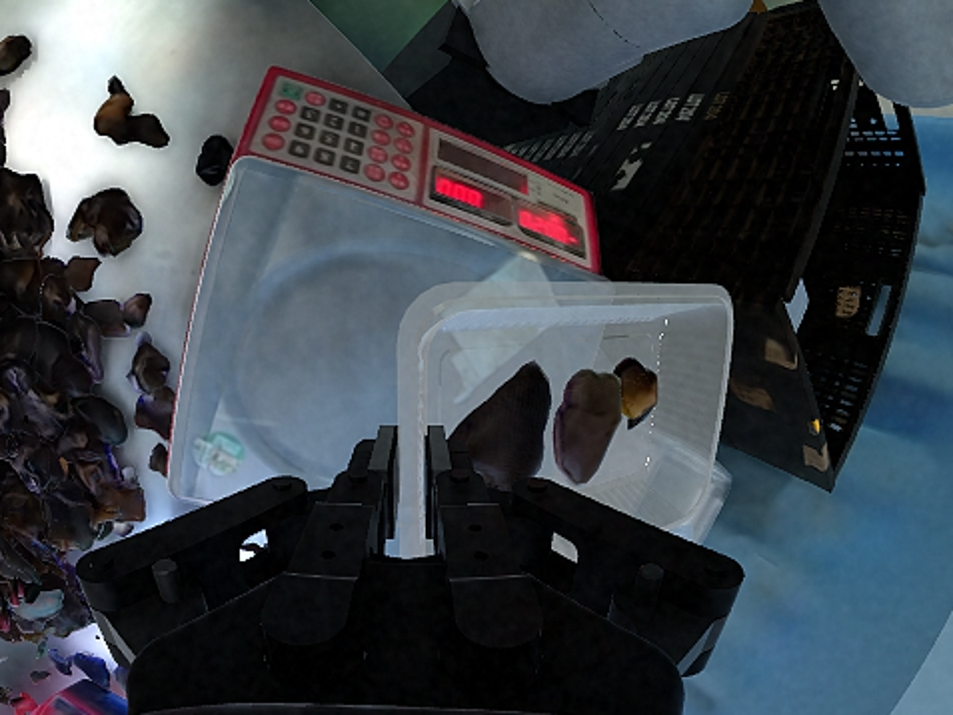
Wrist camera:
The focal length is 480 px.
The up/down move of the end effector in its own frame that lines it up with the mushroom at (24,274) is 6.4 centimetres up.
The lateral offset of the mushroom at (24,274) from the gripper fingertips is 30.4 centimetres left.
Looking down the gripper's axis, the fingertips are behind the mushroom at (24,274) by 14.0 centimetres.
